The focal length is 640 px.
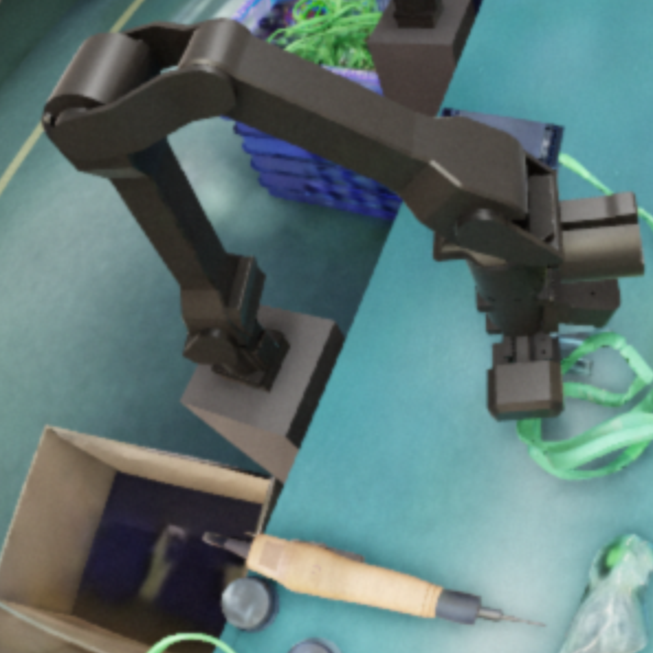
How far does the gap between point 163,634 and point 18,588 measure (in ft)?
0.987

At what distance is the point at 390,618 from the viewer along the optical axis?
529mm

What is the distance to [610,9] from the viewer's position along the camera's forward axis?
2.696 ft

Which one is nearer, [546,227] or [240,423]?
[546,227]

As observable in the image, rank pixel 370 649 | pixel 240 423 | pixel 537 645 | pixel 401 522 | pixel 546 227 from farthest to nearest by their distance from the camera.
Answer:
1. pixel 240 423
2. pixel 401 522
3. pixel 370 649
4. pixel 537 645
5. pixel 546 227

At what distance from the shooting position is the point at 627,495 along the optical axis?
51.6cm

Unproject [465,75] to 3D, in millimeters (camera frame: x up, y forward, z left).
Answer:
(348, 832, -194)

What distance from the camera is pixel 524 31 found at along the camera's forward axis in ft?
2.775

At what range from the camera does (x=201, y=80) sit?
0.318 meters

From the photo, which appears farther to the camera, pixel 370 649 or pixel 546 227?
pixel 370 649

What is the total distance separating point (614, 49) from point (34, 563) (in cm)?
134.6

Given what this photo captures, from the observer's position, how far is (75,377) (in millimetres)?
1735

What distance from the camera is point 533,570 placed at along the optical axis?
513mm

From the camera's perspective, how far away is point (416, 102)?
3.334 feet

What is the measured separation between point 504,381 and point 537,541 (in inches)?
6.13

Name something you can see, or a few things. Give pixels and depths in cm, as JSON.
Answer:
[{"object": "flat green cable", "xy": [563, 458], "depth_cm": 46.4}]

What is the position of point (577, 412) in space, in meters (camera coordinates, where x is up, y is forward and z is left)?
(-0.082, 0.569, -0.235)
